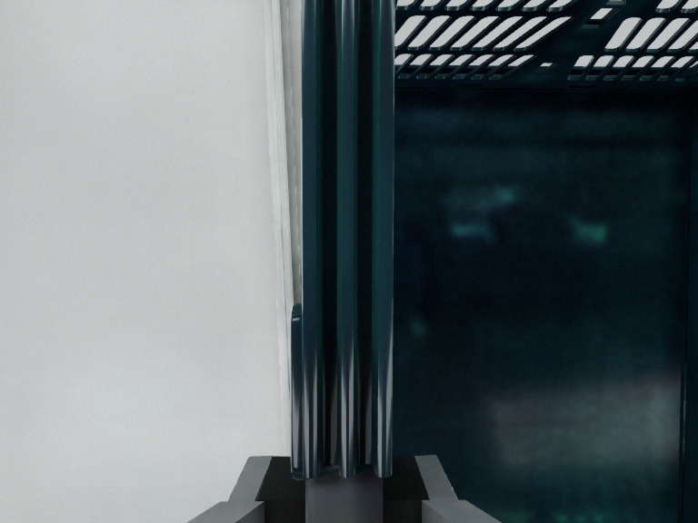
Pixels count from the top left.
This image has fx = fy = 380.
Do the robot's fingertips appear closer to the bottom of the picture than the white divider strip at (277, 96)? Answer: Yes.
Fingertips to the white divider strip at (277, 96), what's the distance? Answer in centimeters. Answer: The gap is 28.5 centimeters.
